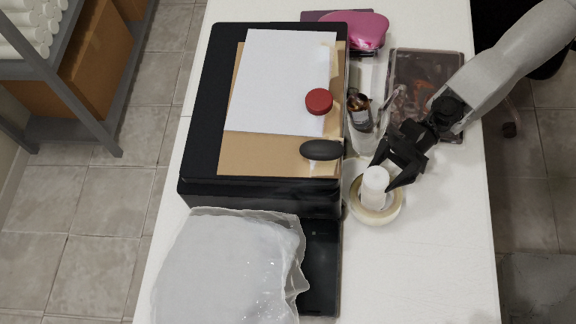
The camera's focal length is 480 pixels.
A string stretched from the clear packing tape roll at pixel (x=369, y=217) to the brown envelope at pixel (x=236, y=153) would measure thirty-one centimetres.
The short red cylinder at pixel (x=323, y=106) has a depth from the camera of ninety-nine centimetres.
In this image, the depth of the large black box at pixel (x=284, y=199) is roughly ninety-nine centimetres.
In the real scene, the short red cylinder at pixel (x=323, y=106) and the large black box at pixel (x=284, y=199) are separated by twenty-one centimetres, point to point.
